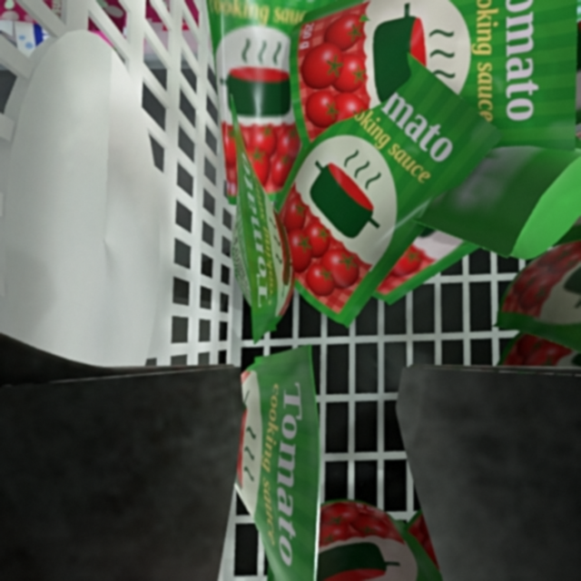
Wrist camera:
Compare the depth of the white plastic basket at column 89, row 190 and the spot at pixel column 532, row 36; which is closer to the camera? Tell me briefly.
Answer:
It's the white plastic basket at column 89, row 190.
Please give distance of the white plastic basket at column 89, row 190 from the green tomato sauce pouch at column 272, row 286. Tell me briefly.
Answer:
Estimated: 0.114 m.
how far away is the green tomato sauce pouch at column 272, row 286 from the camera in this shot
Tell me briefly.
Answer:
Looks like 0.263 m.
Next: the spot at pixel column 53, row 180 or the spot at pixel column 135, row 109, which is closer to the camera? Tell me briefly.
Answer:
That would be the spot at pixel column 53, row 180.
